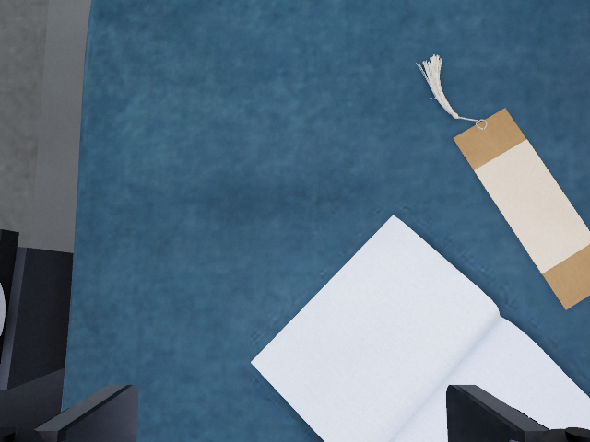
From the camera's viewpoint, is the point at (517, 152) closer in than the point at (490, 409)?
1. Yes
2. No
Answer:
2
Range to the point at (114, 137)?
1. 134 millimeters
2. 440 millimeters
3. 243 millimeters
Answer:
2
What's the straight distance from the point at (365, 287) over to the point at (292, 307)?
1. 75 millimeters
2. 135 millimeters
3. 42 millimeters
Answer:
1
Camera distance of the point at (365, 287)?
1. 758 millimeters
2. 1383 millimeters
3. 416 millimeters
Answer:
3
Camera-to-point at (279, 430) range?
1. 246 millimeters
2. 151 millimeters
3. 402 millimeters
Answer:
3
